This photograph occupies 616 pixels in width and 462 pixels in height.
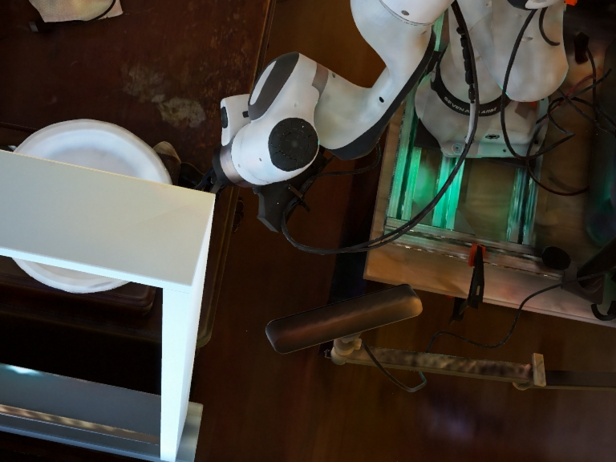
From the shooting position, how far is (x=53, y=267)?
2.009m

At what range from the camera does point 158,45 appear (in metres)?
2.293

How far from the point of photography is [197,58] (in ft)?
7.528

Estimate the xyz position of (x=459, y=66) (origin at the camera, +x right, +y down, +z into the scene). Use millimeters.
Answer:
(227, -246, 2066)

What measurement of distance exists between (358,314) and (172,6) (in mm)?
953

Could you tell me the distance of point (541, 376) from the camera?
63.58 inches

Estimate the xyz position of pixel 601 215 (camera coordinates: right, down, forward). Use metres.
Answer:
(0.468, -0.025, 2.205)

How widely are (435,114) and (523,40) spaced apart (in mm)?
364

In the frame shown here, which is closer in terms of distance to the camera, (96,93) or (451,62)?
(451,62)

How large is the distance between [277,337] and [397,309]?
0.138 m

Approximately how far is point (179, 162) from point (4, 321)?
18.80 inches

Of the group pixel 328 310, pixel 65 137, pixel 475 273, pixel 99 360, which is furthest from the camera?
pixel 99 360

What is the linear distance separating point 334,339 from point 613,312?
0.819m

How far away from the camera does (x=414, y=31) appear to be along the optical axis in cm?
169.4

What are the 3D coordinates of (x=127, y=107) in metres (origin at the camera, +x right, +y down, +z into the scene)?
(-0.295, -0.202, 2.257)

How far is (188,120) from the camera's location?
89.08 inches

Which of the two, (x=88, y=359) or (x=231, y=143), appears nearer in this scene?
(x=231, y=143)

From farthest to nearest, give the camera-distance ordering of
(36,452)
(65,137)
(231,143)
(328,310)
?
(36,452), (65,137), (231,143), (328,310)

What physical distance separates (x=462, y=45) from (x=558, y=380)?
0.449 meters

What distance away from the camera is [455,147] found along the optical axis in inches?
89.19

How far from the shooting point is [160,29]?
230.1 cm

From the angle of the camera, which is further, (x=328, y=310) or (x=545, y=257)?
(x=545, y=257)

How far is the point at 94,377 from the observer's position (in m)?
2.752
